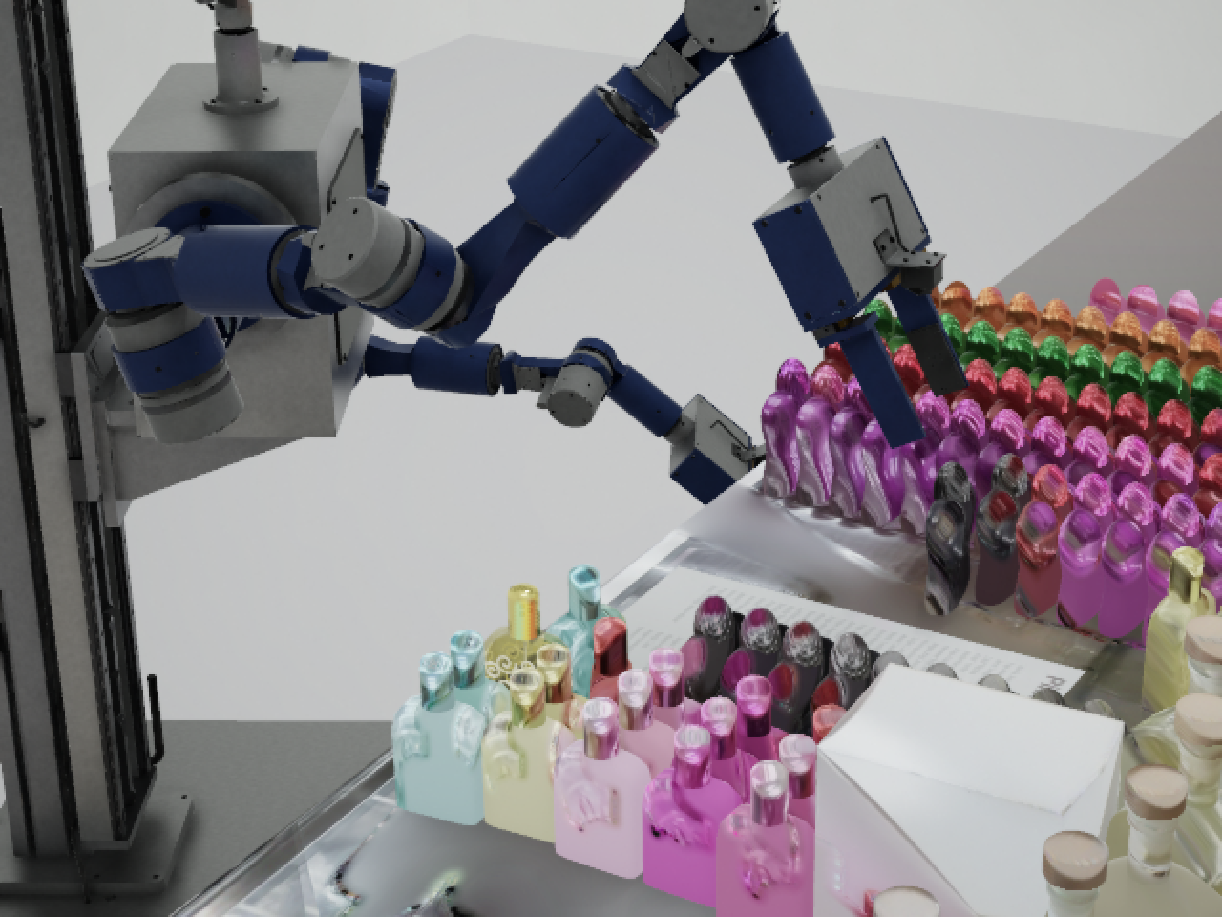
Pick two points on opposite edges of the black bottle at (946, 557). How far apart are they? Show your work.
Physical size ≈ 10.6 cm
Edges: (942, 614), (954, 473)
Apparent size = √((954 − 942)² + (614 − 473)²) = 142 px
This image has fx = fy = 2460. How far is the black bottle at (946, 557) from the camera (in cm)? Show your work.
Depth = focal length × physical size ÷ apparent size = 2460 × 10.6 ÷ 142 = 183.6 cm
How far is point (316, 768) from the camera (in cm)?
267.6
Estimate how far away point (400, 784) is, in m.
1.582
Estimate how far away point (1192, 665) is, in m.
1.446
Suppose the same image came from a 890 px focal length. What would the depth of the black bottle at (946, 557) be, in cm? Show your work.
Depth = focal length × physical size ÷ apparent size = 890 × 10.6 ÷ 142 = 66.4 cm
